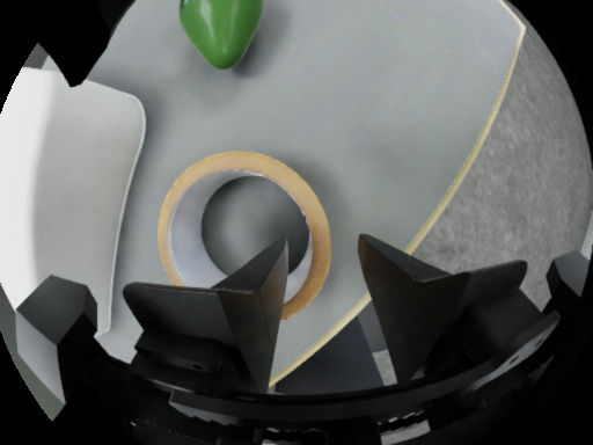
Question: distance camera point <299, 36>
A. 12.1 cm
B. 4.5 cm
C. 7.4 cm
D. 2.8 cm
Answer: A.

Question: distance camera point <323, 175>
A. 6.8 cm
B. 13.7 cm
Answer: B.

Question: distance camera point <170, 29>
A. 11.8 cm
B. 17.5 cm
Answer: A.

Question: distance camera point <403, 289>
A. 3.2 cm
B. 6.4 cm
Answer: B.

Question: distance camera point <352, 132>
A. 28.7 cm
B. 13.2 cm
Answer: B.

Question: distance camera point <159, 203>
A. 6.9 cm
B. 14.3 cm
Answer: B.

